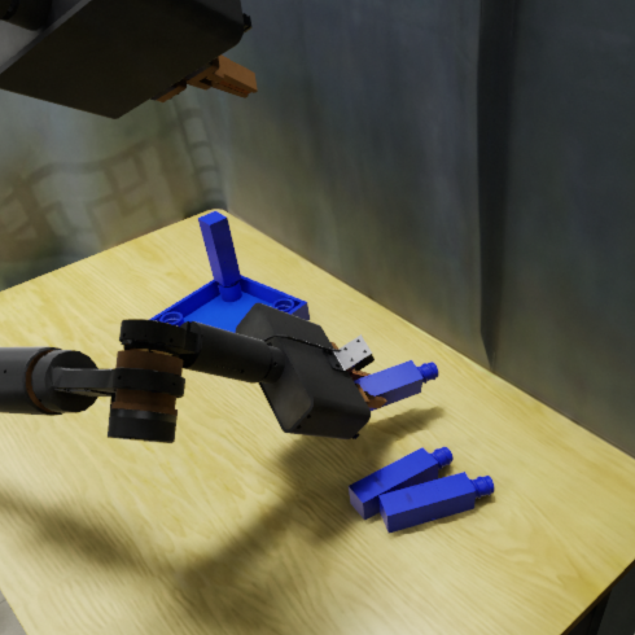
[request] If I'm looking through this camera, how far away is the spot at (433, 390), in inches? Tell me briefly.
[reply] About 34.1 inches.
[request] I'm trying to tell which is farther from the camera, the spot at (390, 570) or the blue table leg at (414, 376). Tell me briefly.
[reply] The blue table leg at (414, 376) is further.
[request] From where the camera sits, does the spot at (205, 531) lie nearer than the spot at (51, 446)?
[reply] yes
